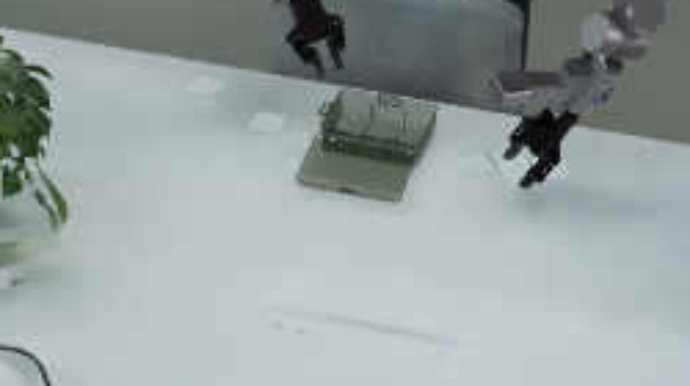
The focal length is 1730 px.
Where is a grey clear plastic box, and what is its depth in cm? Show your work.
Pixel: (379, 144)
Edge pixels: (314, 133), (421, 154)
Span in pixels = sqrt((421 - 314)^2 + (154 - 133)^2) = 109 px
Real span ≈ 17.0 cm
Depth = focal length * real span / span in pixels = 1730 * 17.0 / 109 = 269.8 cm
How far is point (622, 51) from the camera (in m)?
2.41
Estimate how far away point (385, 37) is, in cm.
286.9
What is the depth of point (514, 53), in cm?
279.5
